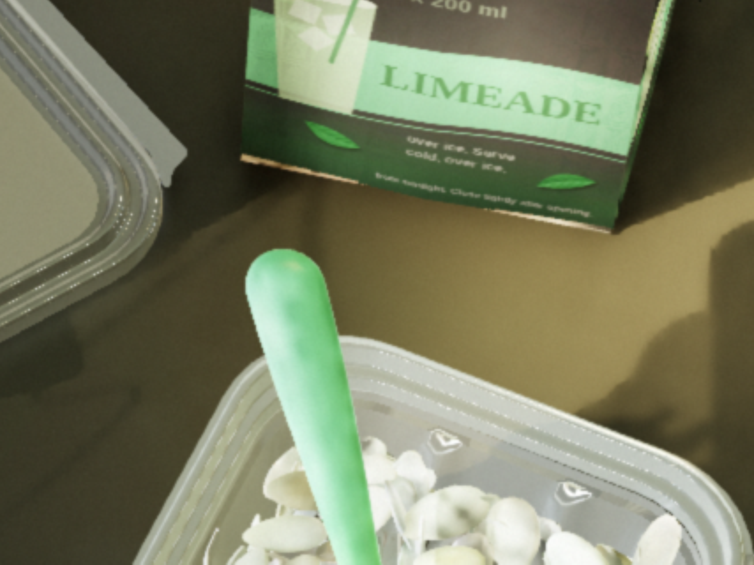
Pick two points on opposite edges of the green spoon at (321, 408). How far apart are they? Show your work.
Actual size ≈ 1.8 cm
Endpoints: (286, 418), (351, 400)
Apparent size = √((351 − 286)² + (418 − 400)²) = 67 px
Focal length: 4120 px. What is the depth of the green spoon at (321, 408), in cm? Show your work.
Distance from the camera = focal length × actual size / apparent size = 4120 × 1.8 / 67 = 110.7 cm
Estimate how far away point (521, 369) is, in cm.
115.3
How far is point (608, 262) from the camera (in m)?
1.178
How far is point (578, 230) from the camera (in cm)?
118.4
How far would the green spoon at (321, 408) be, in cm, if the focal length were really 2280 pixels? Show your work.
Distance from the camera = focal length × actual size / apparent size = 2280 × 1.8 / 67 = 61.3 cm
